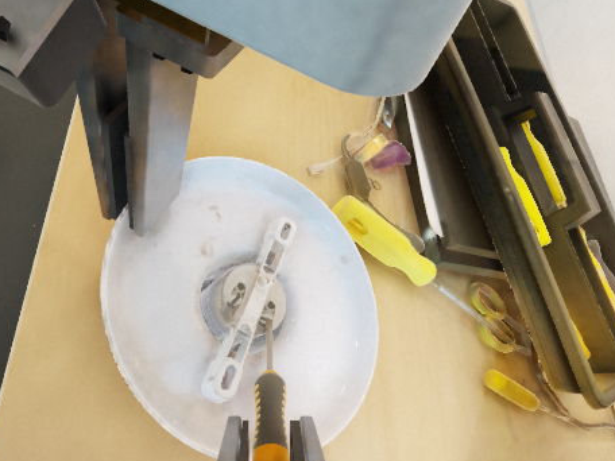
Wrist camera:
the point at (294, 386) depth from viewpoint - 21 cm
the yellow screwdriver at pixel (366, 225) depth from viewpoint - 32 cm
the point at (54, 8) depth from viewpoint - 8 cm
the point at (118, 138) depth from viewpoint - 15 cm
